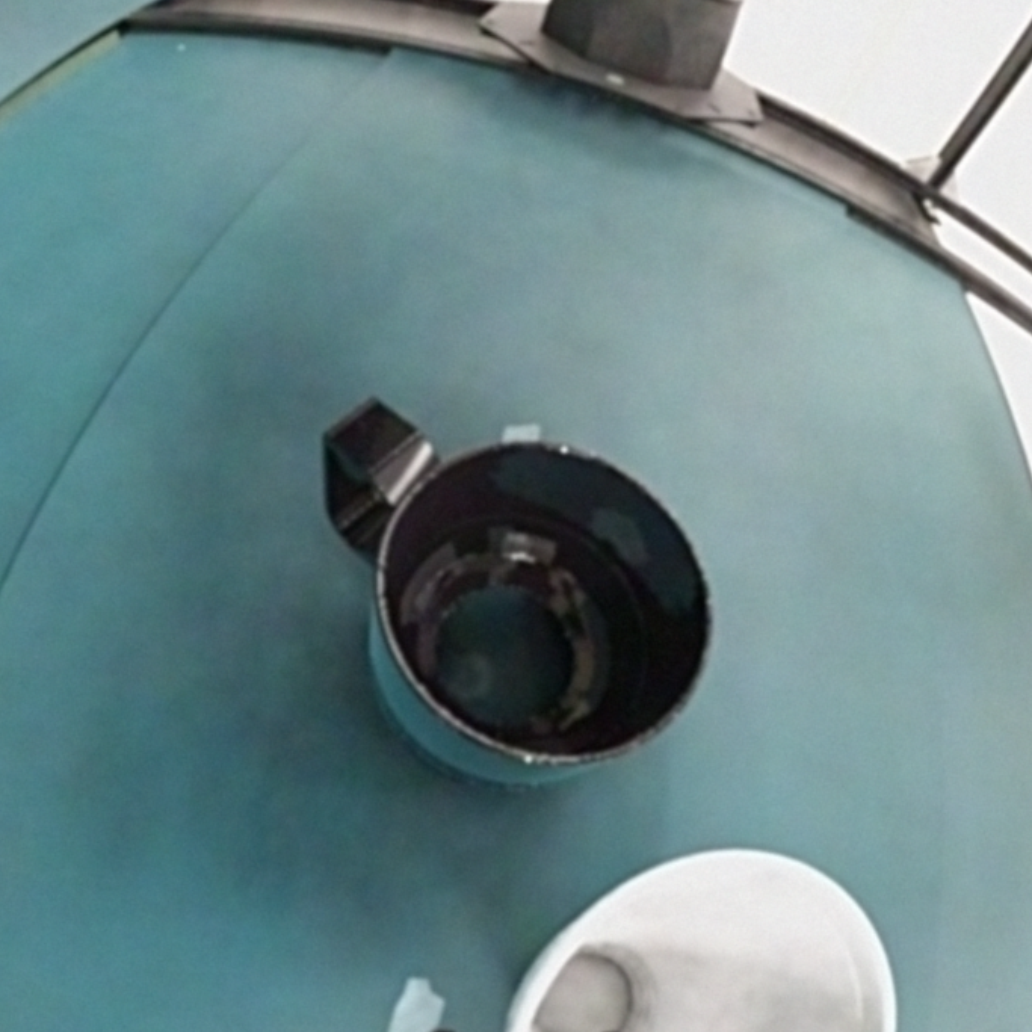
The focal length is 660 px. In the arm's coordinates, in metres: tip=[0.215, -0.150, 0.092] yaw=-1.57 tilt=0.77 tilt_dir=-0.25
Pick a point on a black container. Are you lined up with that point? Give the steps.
Black container: at (650, 627)
Where the gripper would land, going straight down: (511, 1015)
Offset right in the image ≈ 0.040 m
Offset up in the image ≈ 0.091 m
Image right, in the arm's axes = (cos(yaw), sin(yaw)) = (cos(-1.57), sin(-1.57)) = (0.001, -1.000)
Image up, in the arm's axes = (-sin(yaw), cos(yaw)) = (1.000, 0.001)
Move = offset right × image right + offset up × image up = 0.040 × (0.001, -1.000) + 0.091 × (1.000, 0.001) = (0.091, -0.040) m
New position = tip + move = (0.215, -0.150) + (0.091, -0.040) = (0.306, -0.190) m
Distance to move = √(0.091² + (-0.040)²) = 0.099 m
Lined up (within 0.02 m)? 0.099 ≥ 0.02, so no
